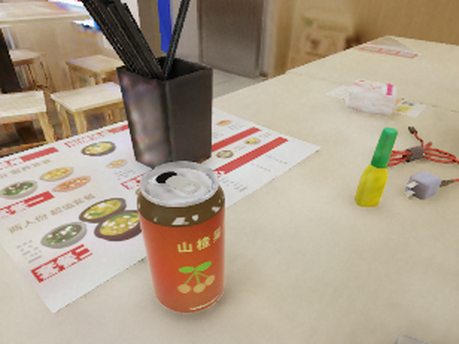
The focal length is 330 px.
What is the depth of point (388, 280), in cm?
31.5
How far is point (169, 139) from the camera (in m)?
0.406
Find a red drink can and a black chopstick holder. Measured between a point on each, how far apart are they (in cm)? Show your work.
Red drink can: pixel (188, 253), depth ≈ 22.9 cm
Black chopstick holder: pixel (184, 100), depth ≈ 39.7 cm
Gap in the image plane ≈ 15.8 cm
Depth gap = 39.7 - 22.9 = 16.8 cm
Total distance = √(gap in the image plane² + depth gap²) = √(15.8² + 16.8²) = 23.1 cm
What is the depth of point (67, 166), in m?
0.457
